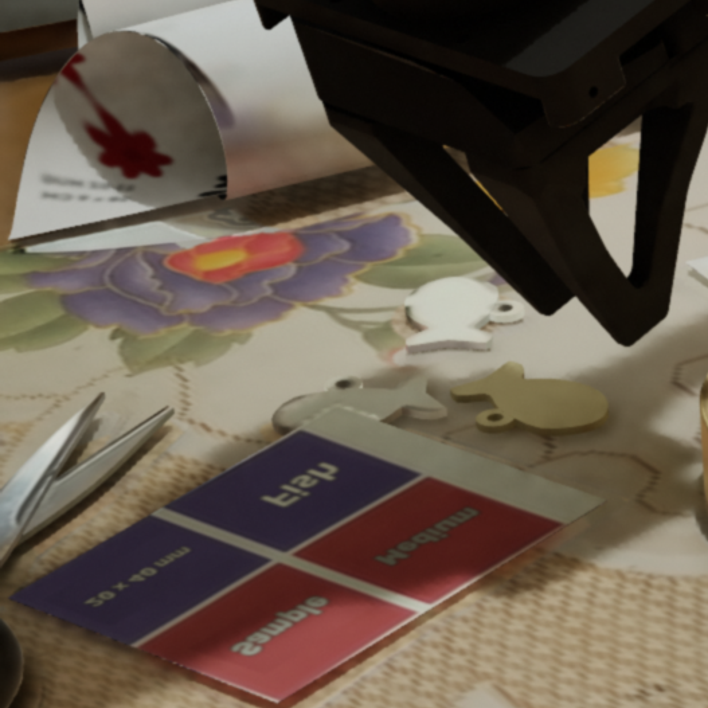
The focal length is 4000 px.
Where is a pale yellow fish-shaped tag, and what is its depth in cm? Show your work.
Position in the image: (571, 409)
Endpoints: (450, 395), (607, 402)
Size in pixels = √((607 − 450)² + (402 − 395)²) = 157 px
Actual size ≈ 3.9 cm
Depth = focal length × actual size ÷ size in pixels = 4000 × 3.9 ÷ 157 = 99.4 cm
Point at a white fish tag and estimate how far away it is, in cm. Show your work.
Position in the image: (339, 387)
Endpoints: (276, 410), (427, 393)
Size in pixels = √((427 − 276)² + (410 − 393)²) = 152 px
Actual size ≈ 3.6 cm
Depth = focal length × actual size ÷ size in pixels = 4000 × 3.6 ÷ 152 = 94.7 cm
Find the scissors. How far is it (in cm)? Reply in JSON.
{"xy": [26, 500], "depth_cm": 90.9}
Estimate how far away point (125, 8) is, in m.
1.10
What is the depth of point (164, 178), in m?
1.08
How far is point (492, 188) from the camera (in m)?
0.86
